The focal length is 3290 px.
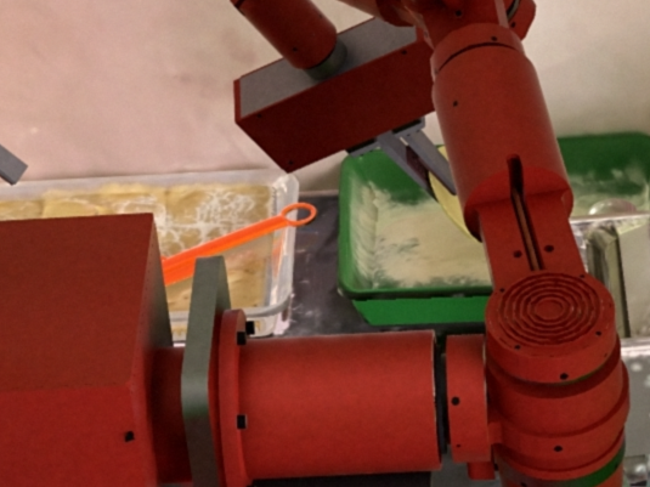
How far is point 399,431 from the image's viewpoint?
1.884 meters

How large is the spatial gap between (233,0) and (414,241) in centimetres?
31.9

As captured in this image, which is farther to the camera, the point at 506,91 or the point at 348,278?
the point at 348,278

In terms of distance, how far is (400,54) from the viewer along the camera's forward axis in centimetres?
238.3

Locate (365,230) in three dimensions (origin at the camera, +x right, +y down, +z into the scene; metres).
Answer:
(0.032, -0.011, 2.597)

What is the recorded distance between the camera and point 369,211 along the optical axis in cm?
262.7

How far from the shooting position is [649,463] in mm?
2313

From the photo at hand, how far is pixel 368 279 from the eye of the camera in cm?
255.7

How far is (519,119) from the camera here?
6.410 feet

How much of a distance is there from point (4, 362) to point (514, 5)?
45.6 centimetres

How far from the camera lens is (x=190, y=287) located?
2.542 meters

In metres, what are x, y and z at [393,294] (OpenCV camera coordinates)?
(0.051, 0.038, 2.471)

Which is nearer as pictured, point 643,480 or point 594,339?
point 594,339

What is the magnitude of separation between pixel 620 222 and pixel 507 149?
470mm

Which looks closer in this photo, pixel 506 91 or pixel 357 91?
pixel 506 91

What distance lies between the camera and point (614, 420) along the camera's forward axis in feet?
6.196

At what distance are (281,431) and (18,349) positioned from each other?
0.159m
